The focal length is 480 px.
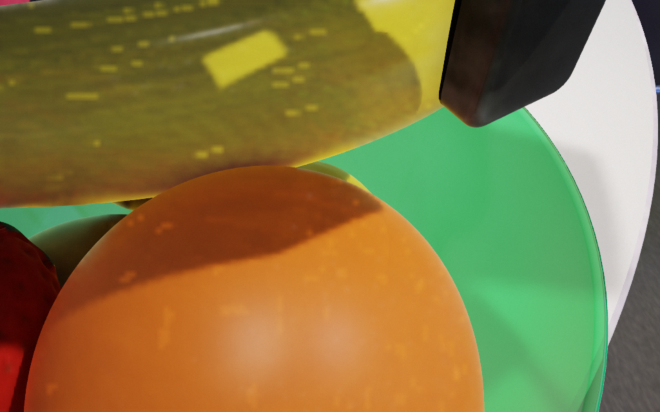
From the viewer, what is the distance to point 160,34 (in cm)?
7.1

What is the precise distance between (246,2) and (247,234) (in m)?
0.038

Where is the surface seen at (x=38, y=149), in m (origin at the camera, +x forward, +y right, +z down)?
(0.072, -0.044, -0.008)

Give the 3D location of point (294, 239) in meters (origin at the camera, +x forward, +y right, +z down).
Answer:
(0.058, -0.004, 0.004)

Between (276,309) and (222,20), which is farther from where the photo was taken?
(222,20)

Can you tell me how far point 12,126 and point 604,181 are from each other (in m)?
0.216

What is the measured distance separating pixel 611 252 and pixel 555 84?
141 millimetres

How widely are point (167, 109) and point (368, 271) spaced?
0.039 metres

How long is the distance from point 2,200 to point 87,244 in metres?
0.028

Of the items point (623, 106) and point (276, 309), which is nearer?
point (276, 309)

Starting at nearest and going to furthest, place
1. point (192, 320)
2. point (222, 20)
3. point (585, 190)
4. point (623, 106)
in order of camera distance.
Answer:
point (192, 320) → point (222, 20) → point (585, 190) → point (623, 106)

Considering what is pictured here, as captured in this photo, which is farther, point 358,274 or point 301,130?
point 301,130

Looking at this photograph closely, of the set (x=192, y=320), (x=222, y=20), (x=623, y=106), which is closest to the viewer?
(x=192, y=320)

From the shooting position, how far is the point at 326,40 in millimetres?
76

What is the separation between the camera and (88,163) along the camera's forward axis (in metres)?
0.075

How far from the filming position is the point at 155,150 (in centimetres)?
7.6

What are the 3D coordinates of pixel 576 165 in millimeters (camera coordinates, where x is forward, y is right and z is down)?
(214, 110, -18)

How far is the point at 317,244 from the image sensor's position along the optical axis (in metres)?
0.058

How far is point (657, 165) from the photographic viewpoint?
49.43 inches

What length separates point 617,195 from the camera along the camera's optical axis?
0.204 metres

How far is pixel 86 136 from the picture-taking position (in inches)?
2.84

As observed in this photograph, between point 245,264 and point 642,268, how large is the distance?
123.0 centimetres

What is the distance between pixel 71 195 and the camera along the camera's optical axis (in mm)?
79
